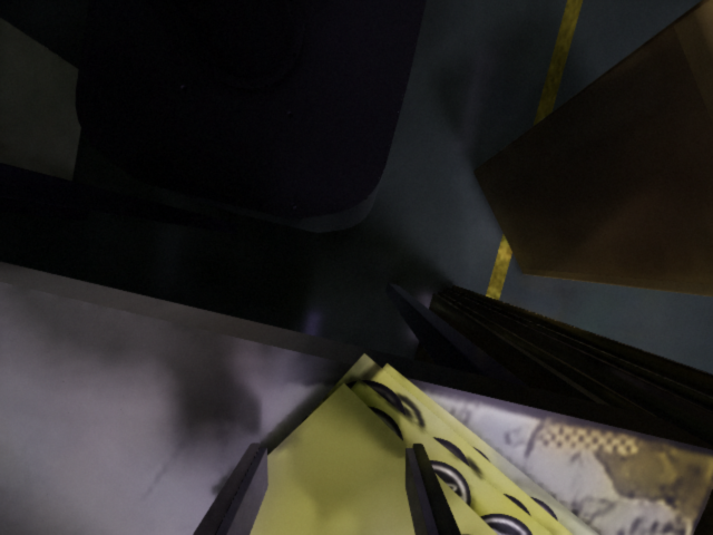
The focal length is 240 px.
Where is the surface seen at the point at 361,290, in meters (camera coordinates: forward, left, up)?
(0.853, -0.018, -0.082)

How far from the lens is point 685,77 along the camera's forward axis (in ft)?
1.017

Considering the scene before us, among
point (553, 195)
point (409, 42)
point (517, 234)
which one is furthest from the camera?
point (517, 234)

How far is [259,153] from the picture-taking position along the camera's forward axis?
43.0cm

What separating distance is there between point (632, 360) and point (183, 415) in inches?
14.51

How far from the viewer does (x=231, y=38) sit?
33.5 cm

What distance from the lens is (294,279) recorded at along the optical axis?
2.794 ft

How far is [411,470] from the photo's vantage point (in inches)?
3.42

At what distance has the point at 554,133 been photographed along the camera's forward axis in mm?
501

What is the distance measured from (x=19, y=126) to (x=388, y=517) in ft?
4.118

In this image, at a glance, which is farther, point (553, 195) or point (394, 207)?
point (394, 207)

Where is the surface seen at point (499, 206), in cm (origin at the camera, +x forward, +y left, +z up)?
(78.2, -47.3, 20.1)

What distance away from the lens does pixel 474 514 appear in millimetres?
111

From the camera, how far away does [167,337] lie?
0.114 metres

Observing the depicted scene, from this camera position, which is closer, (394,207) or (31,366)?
(31,366)

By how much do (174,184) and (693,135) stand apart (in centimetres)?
80.9

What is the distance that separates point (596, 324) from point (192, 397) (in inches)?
47.81
